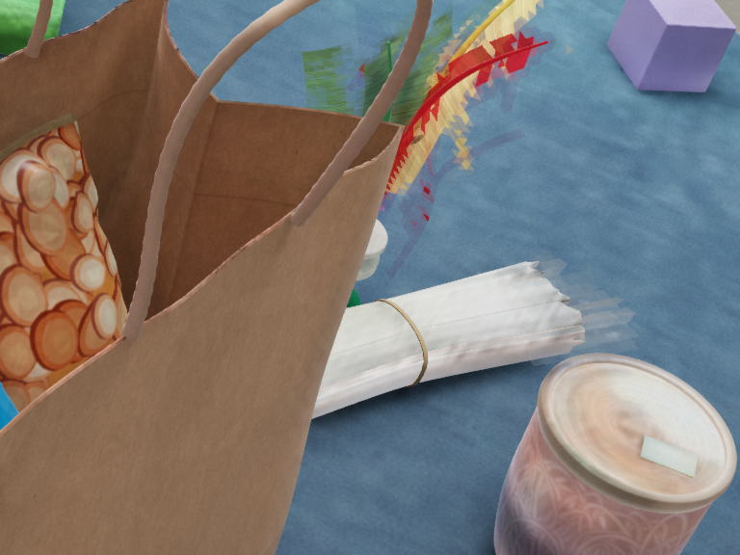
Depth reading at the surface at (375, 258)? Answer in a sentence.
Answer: The range from the camera to the surface at (375, 258) is 858 mm.
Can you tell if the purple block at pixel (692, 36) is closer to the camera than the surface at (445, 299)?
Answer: no
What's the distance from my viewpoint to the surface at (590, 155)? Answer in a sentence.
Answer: From the lens, the surface at (590, 155) is about 1056 mm away.
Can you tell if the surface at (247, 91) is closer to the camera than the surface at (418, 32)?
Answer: no
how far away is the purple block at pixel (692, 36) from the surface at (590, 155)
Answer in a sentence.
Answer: The real-world distance between the surface at (590, 155) and the purple block at pixel (692, 36) is approximately 122 mm.
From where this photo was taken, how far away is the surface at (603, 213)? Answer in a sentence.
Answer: In this image, the depth of the surface at (603, 213) is roughly 1013 mm.
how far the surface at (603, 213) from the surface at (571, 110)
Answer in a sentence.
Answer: As the crow flies, the surface at (603, 213) to the surface at (571, 110) is 102 mm.
